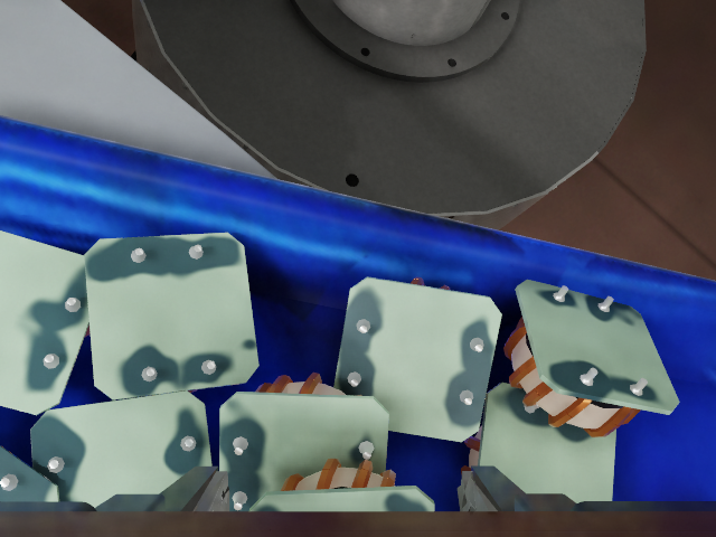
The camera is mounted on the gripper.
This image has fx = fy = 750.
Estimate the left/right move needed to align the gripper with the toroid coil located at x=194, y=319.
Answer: left by 35 millimetres
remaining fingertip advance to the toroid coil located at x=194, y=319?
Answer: 27 millimetres
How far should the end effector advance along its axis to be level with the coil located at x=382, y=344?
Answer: 32 millimetres
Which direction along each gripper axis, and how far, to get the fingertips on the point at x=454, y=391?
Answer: right by 26 millimetres, then up by 18 millimetres, then forward by 34 millimetres
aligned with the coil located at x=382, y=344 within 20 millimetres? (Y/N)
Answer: N
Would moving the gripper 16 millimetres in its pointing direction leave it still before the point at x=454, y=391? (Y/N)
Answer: Y
